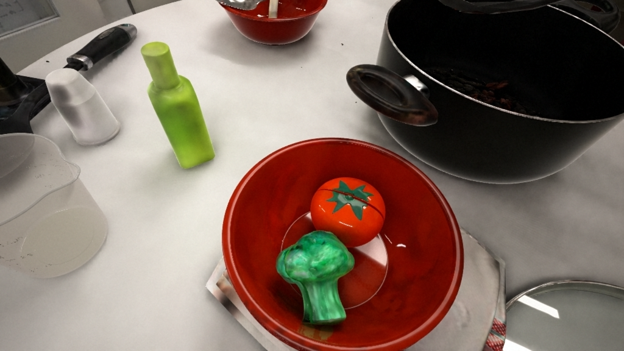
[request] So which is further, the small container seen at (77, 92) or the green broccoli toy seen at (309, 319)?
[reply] The small container, it's more distant.
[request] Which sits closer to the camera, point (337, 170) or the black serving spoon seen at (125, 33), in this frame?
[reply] Going with point (337, 170).
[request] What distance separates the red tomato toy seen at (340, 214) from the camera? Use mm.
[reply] Looks like 226 mm.
